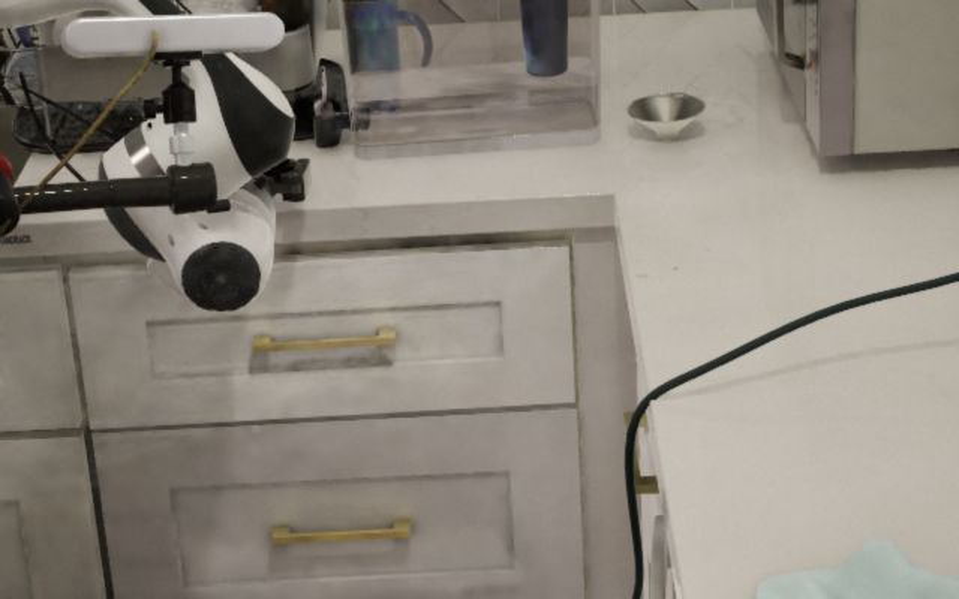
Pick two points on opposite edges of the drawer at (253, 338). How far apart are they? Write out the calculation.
Real size ≈ 51.7 cm
Endpoints: (79, 348), (572, 320)
Size in the image = sqrt((572 - 79)^2 + (348 - 320)^2) = 494 px
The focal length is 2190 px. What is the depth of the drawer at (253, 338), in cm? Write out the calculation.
Distance from the camera = focal length * real size / size in the image = 2190 * 51.7 / 494 = 229.2 cm
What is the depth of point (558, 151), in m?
2.343
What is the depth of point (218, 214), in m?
1.925
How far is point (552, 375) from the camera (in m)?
2.315
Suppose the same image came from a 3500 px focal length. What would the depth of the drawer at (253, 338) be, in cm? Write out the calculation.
Distance from the camera = focal length * real size / size in the image = 3500 * 51.7 / 494 = 366.3 cm
